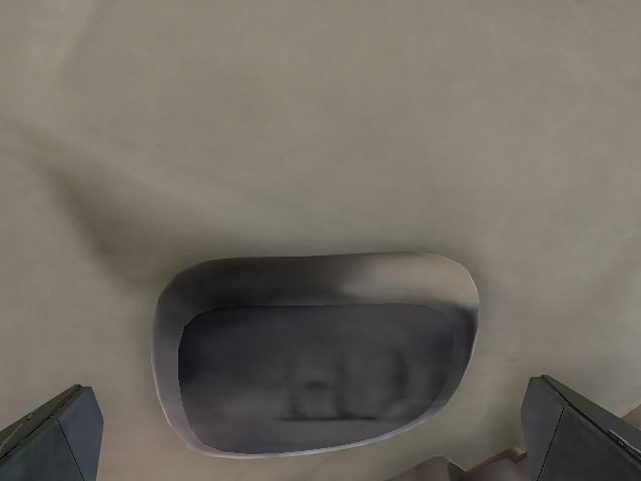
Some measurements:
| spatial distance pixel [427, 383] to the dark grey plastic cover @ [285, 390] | 25 millimeters |
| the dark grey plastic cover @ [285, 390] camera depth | 157 millimeters |
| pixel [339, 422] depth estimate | 162 millimeters |
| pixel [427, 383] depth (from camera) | 156 millimeters |
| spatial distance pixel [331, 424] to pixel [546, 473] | 41 millimeters |
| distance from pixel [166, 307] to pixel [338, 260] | 30 millimeters |
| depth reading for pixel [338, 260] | 148 millimeters |
